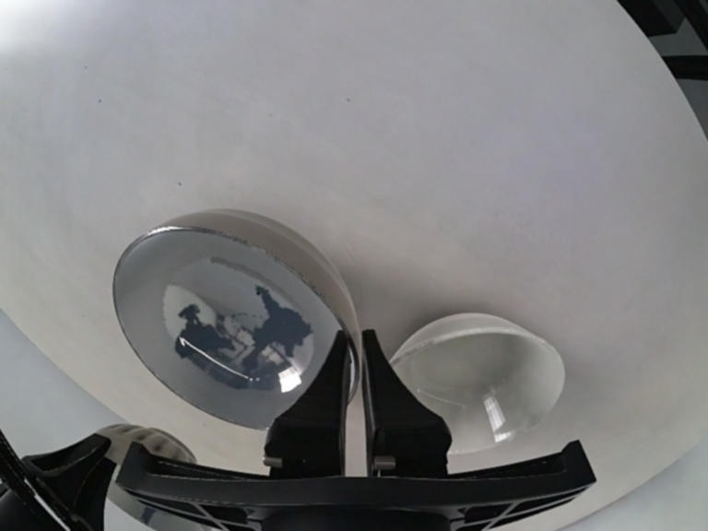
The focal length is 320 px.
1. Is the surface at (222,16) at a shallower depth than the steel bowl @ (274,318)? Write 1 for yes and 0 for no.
1
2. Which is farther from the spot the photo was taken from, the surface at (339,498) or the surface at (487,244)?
The surface at (487,244).
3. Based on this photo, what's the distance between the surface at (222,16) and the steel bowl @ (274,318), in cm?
Approx. 19.4 cm.
